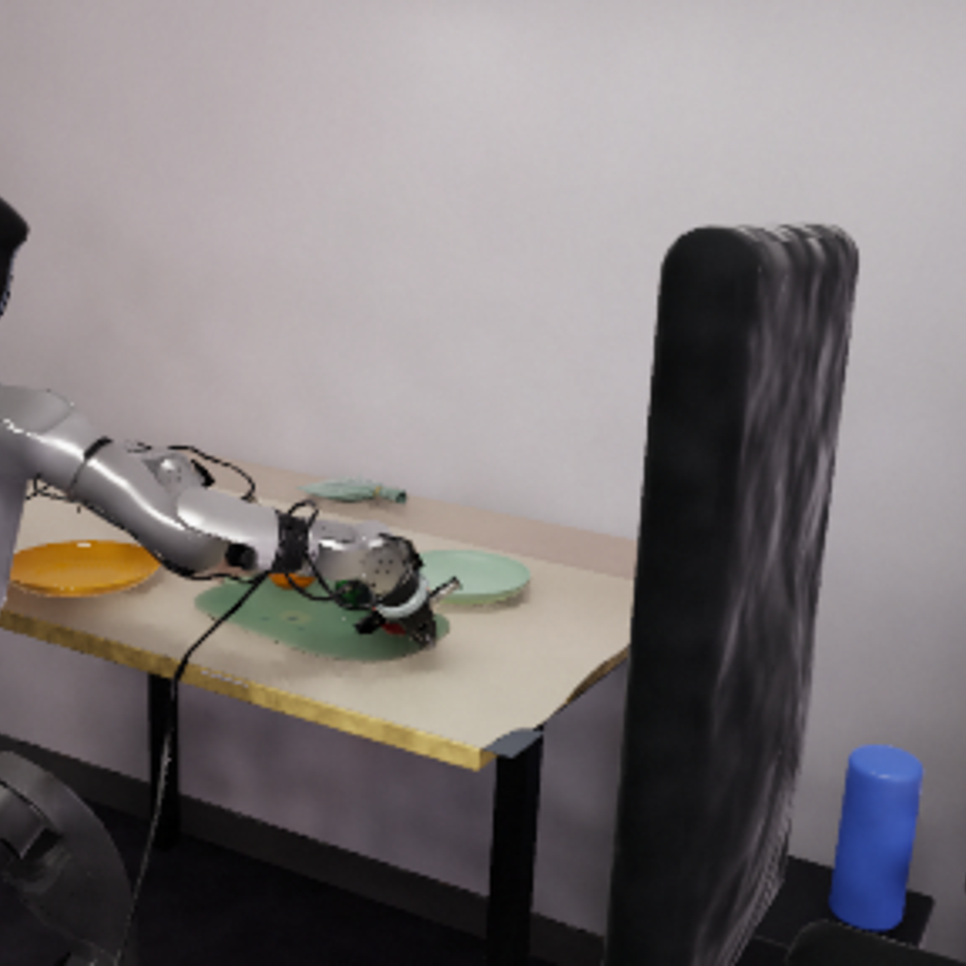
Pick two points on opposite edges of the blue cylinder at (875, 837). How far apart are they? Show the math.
Real size ≈ 9.8 cm
Edges: (839, 832), (911, 842)
Size in the image = √((911 − 839)² + (842 − 832)²) = 73 px
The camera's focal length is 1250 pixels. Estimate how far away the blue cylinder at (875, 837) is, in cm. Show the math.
Distance from the camera = focal length × real size ÷ size in the image = 1250 × 9.8 ÷ 73 = 167.8 cm
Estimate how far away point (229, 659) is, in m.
1.415
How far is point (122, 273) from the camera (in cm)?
233.7
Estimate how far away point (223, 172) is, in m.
2.197
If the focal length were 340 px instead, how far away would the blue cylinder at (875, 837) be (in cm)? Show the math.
Distance from the camera = focal length × real size ÷ size in the image = 340 × 9.8 ÷ 73 = 45.6 cm
